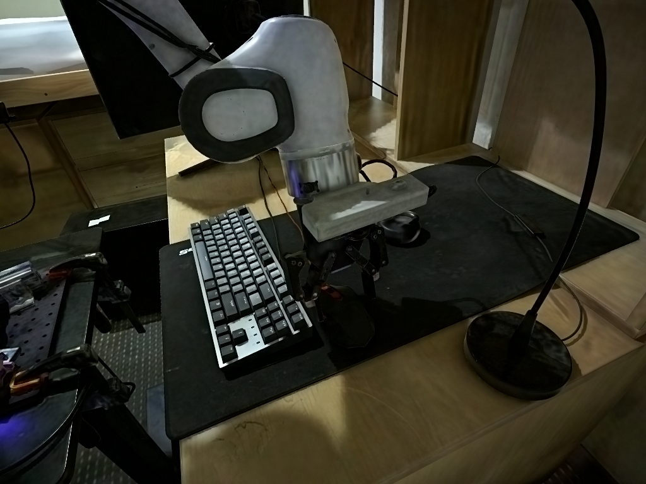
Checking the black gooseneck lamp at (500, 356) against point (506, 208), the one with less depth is the black gooseneck lamp at (500, 356).
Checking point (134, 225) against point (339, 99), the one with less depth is point (339, 99).
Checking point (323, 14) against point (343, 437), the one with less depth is point (343, 437).
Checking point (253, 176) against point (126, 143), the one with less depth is point (253, 176).
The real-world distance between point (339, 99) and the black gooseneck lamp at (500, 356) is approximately 360 mm.
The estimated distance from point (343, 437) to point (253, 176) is 702 mm.
